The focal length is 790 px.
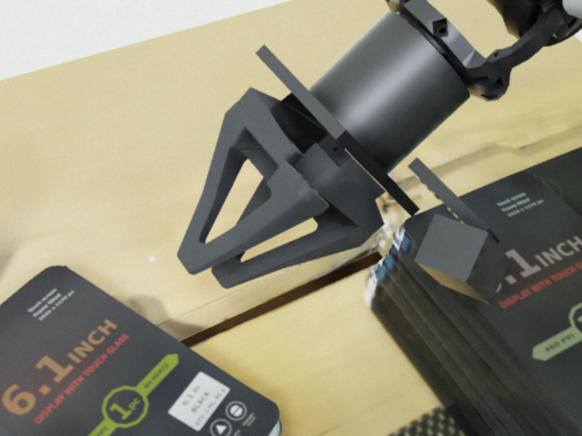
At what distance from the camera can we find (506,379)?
1.268 ft

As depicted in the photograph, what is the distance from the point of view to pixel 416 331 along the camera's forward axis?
18.26 inches

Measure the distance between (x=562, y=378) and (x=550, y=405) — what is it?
0.014 m

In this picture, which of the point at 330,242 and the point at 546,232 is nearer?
the point at 330,242

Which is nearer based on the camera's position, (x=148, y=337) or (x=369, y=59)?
(x=369, y=59)

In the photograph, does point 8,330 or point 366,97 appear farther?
point 8,330

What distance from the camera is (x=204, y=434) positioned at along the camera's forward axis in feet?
1.316

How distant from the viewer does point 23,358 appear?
1.387ft

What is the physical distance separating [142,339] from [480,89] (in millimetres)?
224

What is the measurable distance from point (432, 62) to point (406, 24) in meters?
0.021

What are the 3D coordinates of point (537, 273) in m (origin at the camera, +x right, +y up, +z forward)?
(0.126, -0.028, 0.403)

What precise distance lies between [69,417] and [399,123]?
8.75 inches

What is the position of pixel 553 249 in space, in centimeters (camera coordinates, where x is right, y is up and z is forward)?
(13.8, -1.6, 41.5)

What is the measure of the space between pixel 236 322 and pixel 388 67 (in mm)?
216

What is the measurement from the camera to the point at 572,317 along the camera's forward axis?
1.264 feet

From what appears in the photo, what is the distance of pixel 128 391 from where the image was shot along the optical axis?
0.414m

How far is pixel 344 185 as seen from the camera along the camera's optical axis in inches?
14.02

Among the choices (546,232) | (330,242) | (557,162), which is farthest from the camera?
(557,162)

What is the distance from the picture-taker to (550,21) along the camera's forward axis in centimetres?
34.1

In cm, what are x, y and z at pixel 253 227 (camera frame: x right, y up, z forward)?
(-1.7, -0.4, 35.7)

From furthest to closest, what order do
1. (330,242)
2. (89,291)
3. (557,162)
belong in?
(557,162) > (89,291) > (330,242)

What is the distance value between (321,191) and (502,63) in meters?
0.097

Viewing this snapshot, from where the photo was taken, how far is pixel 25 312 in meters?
0.442
